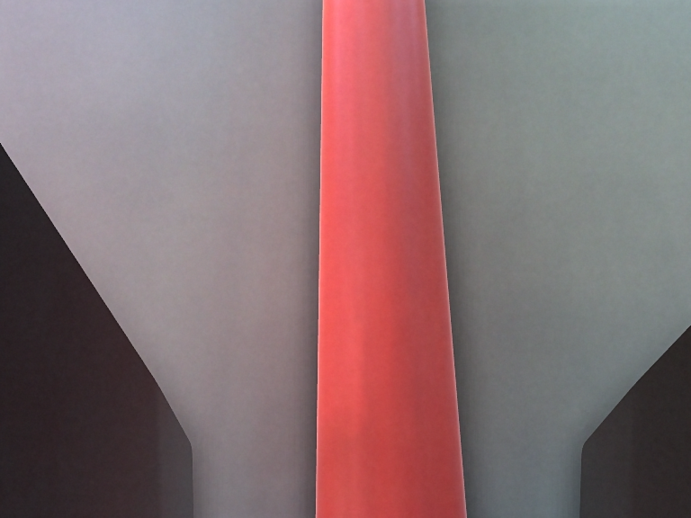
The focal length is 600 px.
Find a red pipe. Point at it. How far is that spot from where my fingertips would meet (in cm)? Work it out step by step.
Where the fingertips would meet: at (386, 482), depth ≈ 8.0 cm
Red pipe: at (363, 298), depth ≈ 8.4 cm
Forward = object depth − fingertip depth = 8.4 − 8.0 = 0.4 cm
Right of the fingertips ≈ -0.3 cm
Down from the fingertips ≈ -2.4 cm
Total distance = √(forward² + right² + down²) = √(0.4² + (-0.3)² + (-2.4)²) = 2.5 cm
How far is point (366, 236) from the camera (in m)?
0.088
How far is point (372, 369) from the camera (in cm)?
8.0
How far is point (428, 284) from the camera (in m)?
0.087
